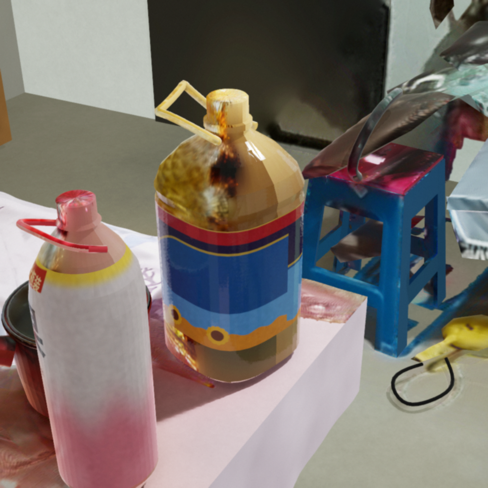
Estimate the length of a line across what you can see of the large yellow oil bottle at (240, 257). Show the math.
Actual size ≈ 16.6 cm
Opposite edges: (159, 258), (302, 257)
Size in the image = √((302 - 159)² + (258 - 257)²) = 143 px
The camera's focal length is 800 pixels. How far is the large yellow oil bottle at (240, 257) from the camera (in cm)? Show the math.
Depth = focal length × actual size / size in the image = 800 × 16.6 / 143 = 92.9 cm
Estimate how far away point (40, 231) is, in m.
0.634
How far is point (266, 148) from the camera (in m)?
0.867
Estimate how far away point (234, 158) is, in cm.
84.4
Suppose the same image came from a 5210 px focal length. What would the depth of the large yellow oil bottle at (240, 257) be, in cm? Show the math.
Depth = focal length × actual size / size in the image = 5210 × 16.6 / 143 = 604.8 cm
